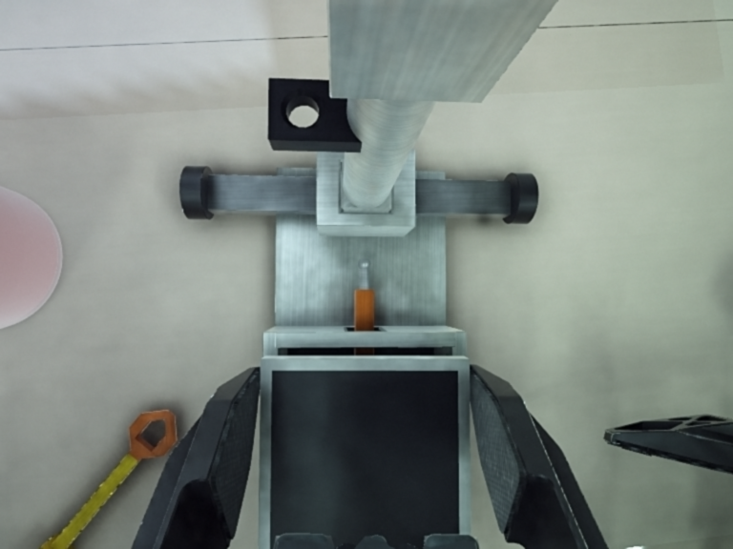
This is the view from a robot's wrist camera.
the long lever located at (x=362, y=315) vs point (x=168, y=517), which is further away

The long lever located at (x=362, y=315)

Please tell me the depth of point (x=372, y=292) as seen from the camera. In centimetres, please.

18.8 centimetres

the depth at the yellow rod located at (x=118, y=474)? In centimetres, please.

19.3 centimetres

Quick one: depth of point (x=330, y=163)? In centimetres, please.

17.6 centimetres

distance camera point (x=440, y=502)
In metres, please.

0.148 metres

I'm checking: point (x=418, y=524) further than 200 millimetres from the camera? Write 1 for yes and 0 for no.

0

